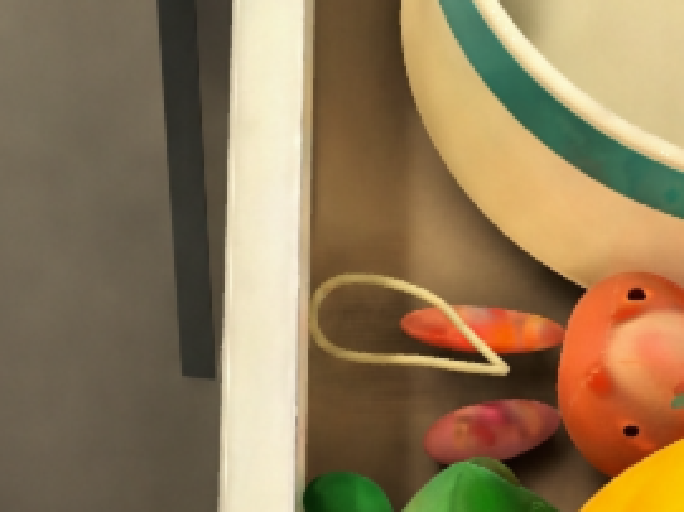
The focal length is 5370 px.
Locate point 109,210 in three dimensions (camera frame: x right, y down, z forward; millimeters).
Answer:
(-66, -13, 1536)

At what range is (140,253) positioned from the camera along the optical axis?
5.015 feet

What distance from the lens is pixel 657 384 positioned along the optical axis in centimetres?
91.4

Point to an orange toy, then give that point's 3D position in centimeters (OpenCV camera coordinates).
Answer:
(632, 389), at (4.9, 2.3, 91.5)

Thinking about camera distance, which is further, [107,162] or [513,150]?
[107,162]

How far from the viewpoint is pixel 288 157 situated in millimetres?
888

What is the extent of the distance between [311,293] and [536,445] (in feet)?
0.17

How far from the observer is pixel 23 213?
1.54 metres

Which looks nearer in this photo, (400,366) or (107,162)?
(400,366)

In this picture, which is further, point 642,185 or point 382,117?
point 382,117

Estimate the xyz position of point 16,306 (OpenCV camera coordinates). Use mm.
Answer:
(-92, 14, 1520)

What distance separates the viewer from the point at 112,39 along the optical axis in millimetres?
1566

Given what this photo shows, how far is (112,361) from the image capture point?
151.0cm

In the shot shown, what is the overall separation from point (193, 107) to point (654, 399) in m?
0.43

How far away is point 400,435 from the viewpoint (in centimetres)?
94.1

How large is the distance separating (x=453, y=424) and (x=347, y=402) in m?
0.02

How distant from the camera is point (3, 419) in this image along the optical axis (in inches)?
59.09

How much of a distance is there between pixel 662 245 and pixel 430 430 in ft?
0.17
